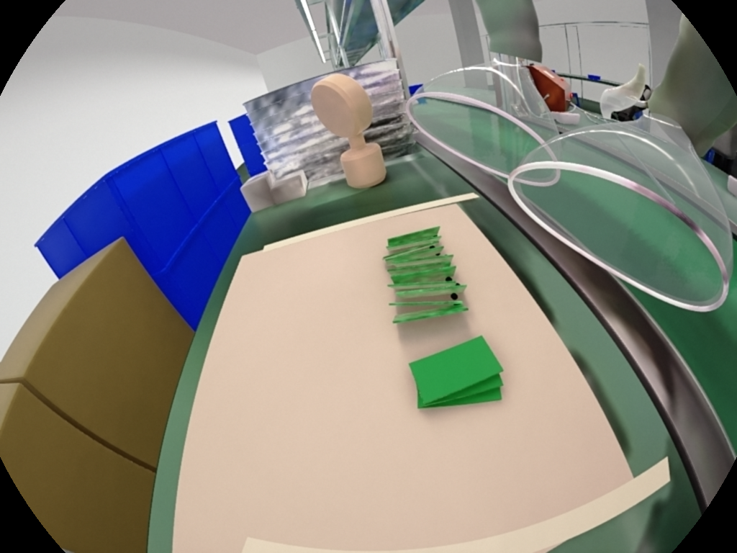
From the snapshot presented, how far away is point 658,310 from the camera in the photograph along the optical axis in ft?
0.481

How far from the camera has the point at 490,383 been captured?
5.92 inches

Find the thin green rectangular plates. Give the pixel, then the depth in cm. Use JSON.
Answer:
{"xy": [412, 275], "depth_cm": 21.9}

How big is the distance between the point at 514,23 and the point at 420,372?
28.6 cm

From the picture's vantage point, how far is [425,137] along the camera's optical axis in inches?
24.01

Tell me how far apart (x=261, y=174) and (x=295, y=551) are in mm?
549

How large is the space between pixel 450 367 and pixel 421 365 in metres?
0.019

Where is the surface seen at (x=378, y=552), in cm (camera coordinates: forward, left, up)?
(9.5, -0.5, -14.1)

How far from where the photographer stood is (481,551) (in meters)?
0.084

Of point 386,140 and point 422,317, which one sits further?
point 386,140

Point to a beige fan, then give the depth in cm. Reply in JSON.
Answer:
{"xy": [337, 113], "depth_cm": 37.3}

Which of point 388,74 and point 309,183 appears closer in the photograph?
point 388,74

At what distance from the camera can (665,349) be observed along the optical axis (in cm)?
11.9

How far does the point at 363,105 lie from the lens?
0.347 metres

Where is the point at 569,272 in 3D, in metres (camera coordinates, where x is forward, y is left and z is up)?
(0.203, -0.175, 0.003)

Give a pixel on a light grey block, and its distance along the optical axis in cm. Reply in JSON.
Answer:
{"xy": [254, 193], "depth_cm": 46.9}

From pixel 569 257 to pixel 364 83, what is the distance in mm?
451

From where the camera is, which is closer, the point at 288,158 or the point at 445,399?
the point at 445,399

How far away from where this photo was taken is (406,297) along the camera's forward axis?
229 millimetres

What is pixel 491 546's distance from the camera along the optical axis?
0.277ft
